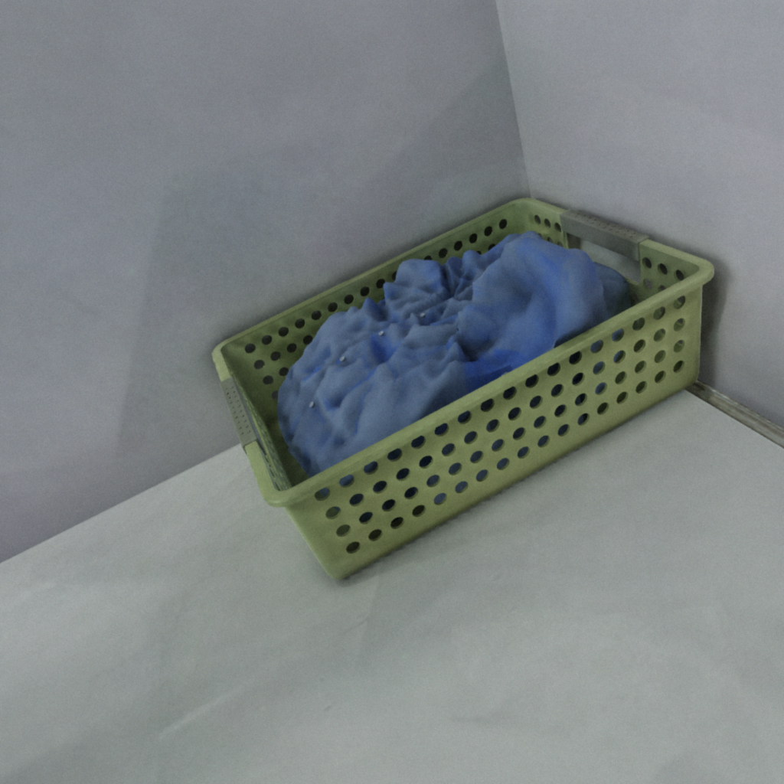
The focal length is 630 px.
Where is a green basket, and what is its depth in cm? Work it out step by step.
Pixel: (628, 382)
Edge pixels: (254, 474), (692, 254)
Apparent size = sqrt((692 - 254)^2 + (474 - 254)^2) = 490 px
Actual size ≈ 28.7 cm
Distance = focal length * actual size / apparent size = 630 * 28.7 / 490 = 36.9 cm
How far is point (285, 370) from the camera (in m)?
0.523
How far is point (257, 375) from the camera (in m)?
0.498
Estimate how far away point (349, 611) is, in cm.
34.9
